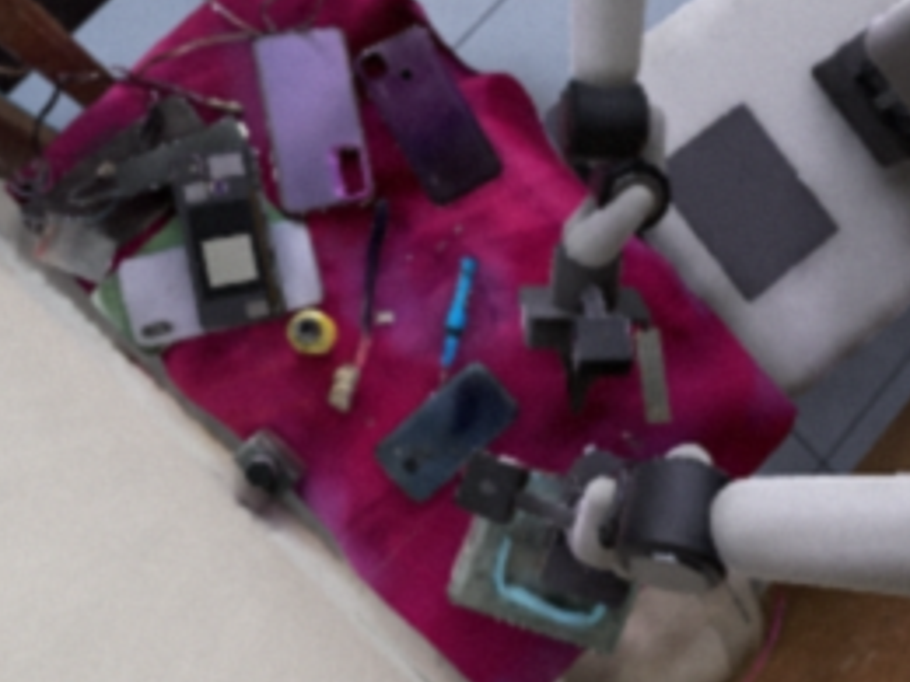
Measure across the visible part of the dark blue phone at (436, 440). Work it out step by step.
True size ≈ 12.3 cm
Edges: (394, 478), (500, 384)
Size in pixels = √((500 - 394)² + (478 - 384)²) = 142 px
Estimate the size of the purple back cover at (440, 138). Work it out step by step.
True size ≈ 15.6 cm
Edges: (386, 42), (471, 192)
Size in pixels = √((471 - 386)² + (192 - 42)²) = 172 px
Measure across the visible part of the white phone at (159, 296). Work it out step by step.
True size ≈ 7.6 cm
Edges: (149, 256), (171, 342)
Size in pixels = √((171 - 149)² + (342 - 256)²) = 89 px
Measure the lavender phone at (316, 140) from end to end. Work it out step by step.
True size ≈ 16.2 cm
Edges: (298, 31), (328, 209)
Size in pixels = √((328 - 298)² + (209 - 31)²) = 181 px
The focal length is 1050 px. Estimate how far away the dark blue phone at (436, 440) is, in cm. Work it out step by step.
Depth = focal length · true size / size in pixels = 1050 · 12.3 / 142 = 91.0 cm
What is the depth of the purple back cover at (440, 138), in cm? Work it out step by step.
Depth = focal length · true size / size in pixels = 1050 · 15.6 / 172 = 95.2 cm
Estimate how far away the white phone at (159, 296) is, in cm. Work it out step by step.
Depth = focal length · true size / size in pixels = 1050 · 7.6 / 89 = 89.7 cm
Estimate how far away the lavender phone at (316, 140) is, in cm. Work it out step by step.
Depth = focal length · true size / size in pixels = 1050 · 16.2 / 181 = 94.0 cm
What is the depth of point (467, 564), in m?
0.83
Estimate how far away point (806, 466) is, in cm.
145.4
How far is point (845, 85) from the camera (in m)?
1.24
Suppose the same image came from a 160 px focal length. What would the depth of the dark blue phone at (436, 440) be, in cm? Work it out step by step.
Depth = focal length · true size / size in pixels = 160 · 12.3 / 142 = 13.9 cm
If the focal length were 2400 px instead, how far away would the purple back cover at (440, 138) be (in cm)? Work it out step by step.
Depth = focal length · true size / size in pixels = 2400 · 15.6 / 172 = 217.7 cm
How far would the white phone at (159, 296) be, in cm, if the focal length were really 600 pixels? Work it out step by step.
Depth = focal length · true size / size in pixels = 600 · 7.6 / 89 = 51.2 cm
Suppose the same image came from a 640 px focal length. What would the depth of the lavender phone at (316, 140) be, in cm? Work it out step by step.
Depth = focal length · true size / size in pixels = 640 · 16.2 / 181 = 57.3 cm
